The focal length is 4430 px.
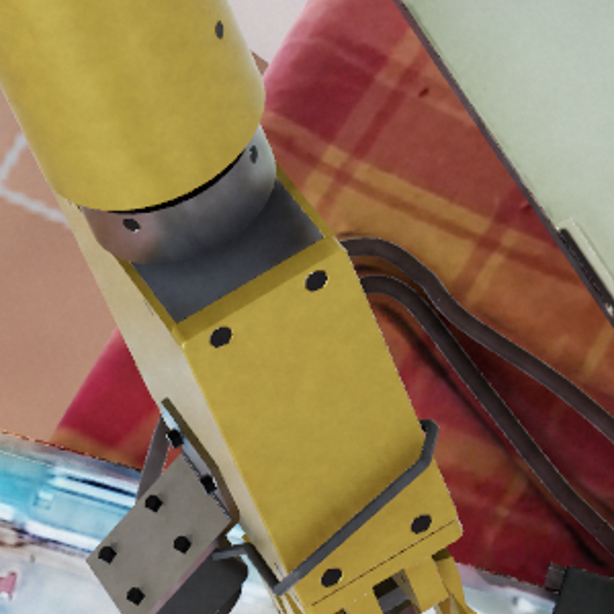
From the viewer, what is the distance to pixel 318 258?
916mm

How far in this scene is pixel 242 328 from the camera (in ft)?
3.00

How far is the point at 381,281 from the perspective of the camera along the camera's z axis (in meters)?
1.28

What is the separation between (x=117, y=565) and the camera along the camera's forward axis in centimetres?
100.1

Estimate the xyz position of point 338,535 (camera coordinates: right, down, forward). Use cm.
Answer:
(0.7, 4.9, 95.5)

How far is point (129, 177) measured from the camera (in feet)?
2.97

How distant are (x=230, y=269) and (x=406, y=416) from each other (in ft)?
0.18

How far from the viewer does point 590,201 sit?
1167mm

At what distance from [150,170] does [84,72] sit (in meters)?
0.03

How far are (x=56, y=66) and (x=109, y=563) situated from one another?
159 mm

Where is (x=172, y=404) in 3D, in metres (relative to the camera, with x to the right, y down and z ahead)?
(-0.030, 0.022, 0.990)

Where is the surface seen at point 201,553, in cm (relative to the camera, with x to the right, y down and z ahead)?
(-2.3, 5.5, 98.6)

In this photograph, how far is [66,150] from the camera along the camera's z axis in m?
0.90

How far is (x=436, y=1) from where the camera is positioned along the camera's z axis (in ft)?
3.93

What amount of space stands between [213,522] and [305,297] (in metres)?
0.09

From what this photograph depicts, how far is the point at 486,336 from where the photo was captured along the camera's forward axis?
126.6 cm
